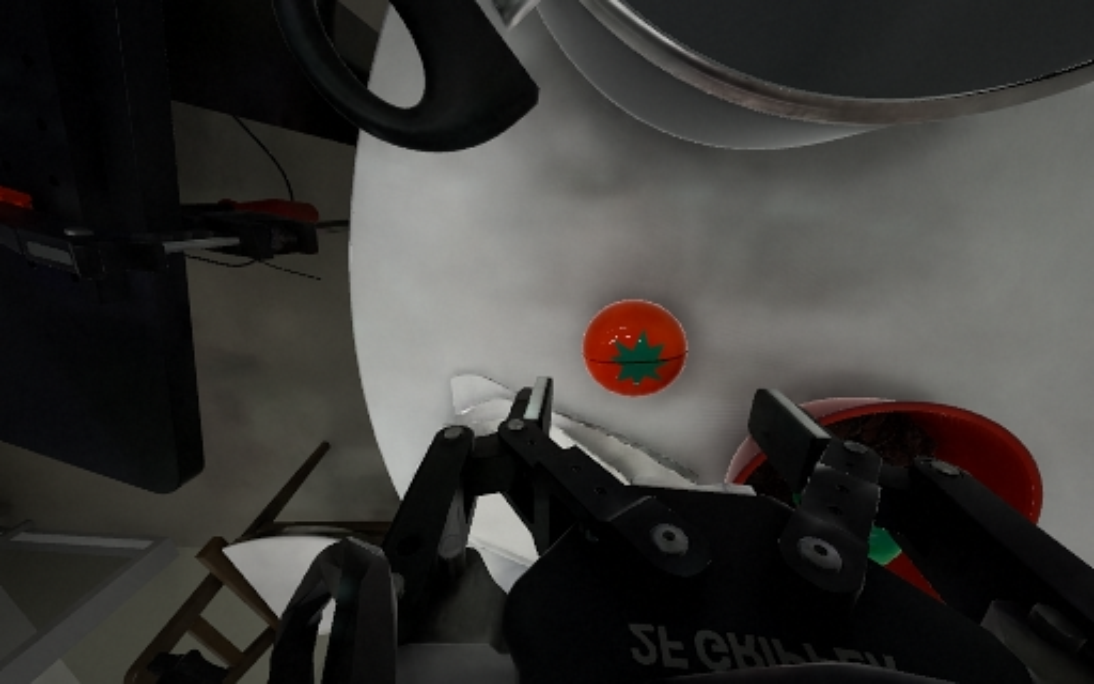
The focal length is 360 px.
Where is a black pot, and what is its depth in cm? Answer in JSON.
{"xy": [458, 112], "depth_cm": 10.5}
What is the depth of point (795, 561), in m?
0.062
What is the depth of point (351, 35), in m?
0.370
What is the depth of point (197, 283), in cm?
110.1
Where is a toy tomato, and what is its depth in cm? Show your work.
Location: (620, 332)
Edge pixels: (583, 348), (687, 348)
Apparent span = 687 − 583 = 104 px
True span ≈ 5.7 cm
Depth = focal length × true span ÷ apparent span = 360 × 5.7 ÷ 104 = 19.7 cm
